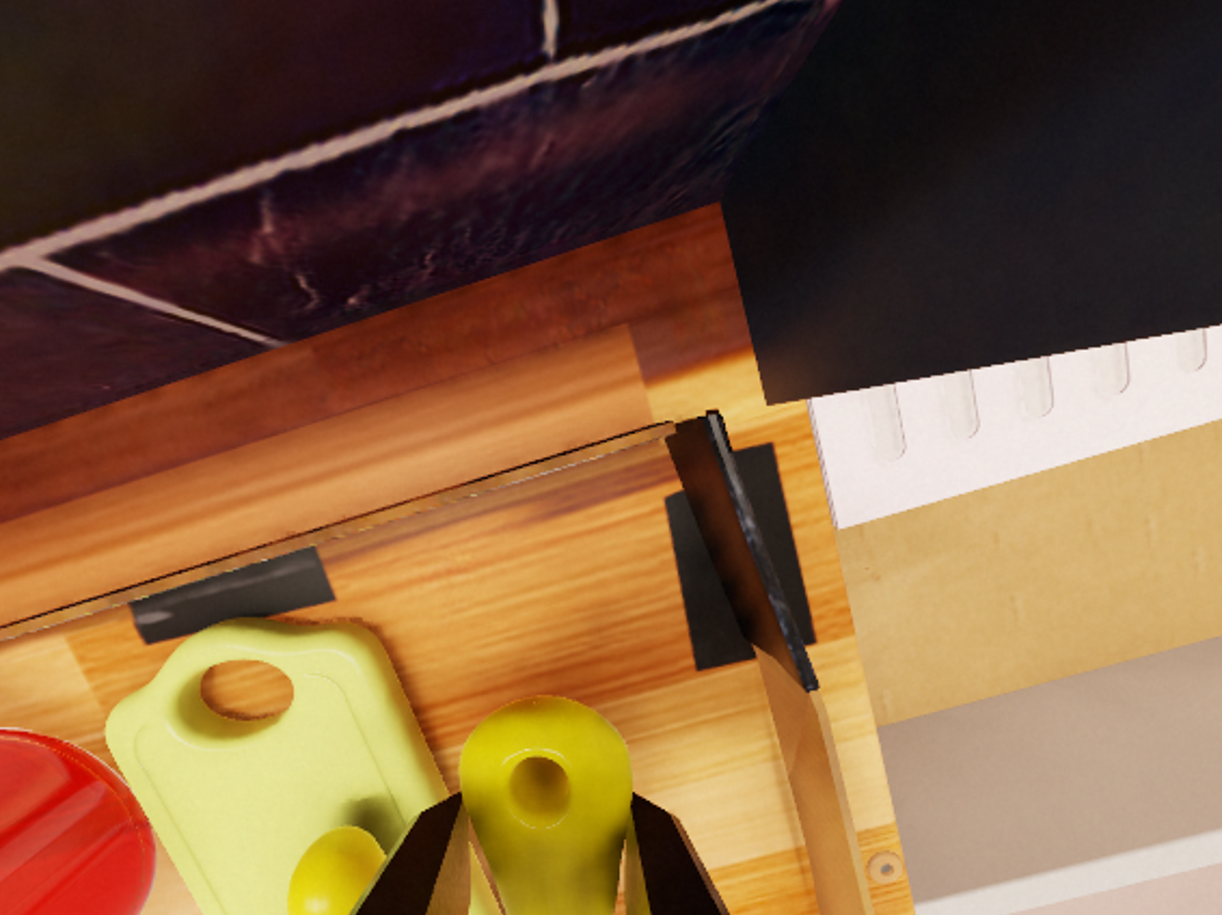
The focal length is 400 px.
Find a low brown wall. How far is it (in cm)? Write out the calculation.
Pixel: (307, 540)
Endpoints: (101, 602), (375, 518)
Size in the image = √((375 − 101)² + (602 − 518)²) = 287 px
Physical size ≈ 6.5 cm
Distance from the camera = focal length × physical size / size in the image = 400 × 6.5 / 287 = 9.1 cm
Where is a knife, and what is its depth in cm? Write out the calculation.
Pixel: (547, 847)
Endpoints: (485, 857), (621, 857)
Size in the image = 621 − 485 = 136 px
Physical size ≈ 2.4 cm
Distance from the camera = focal length × physical size / size in the image = 400 × 2.4 / 136 = 7.1 cm
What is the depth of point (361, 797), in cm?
10.9
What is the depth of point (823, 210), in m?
0.066
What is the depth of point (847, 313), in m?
0.068
